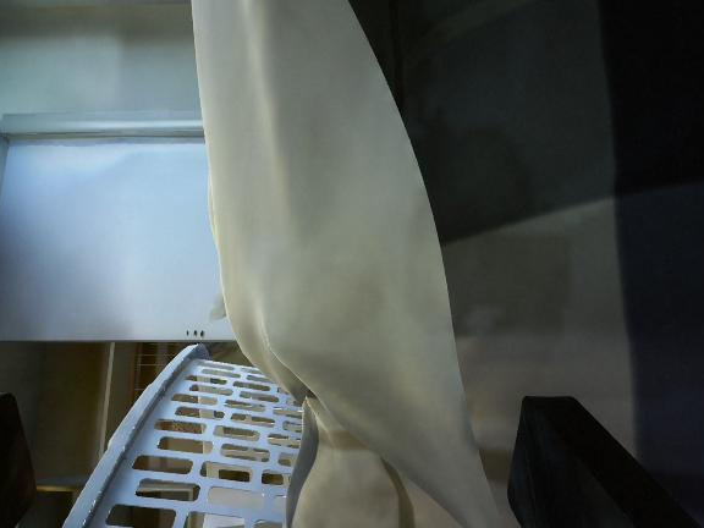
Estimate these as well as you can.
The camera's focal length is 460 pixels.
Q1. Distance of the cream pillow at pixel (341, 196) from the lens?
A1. Around 4 in.

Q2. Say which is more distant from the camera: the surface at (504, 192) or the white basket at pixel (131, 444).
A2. The white basket at pixel (131, 444).

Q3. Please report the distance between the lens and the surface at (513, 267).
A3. Around 6 in.

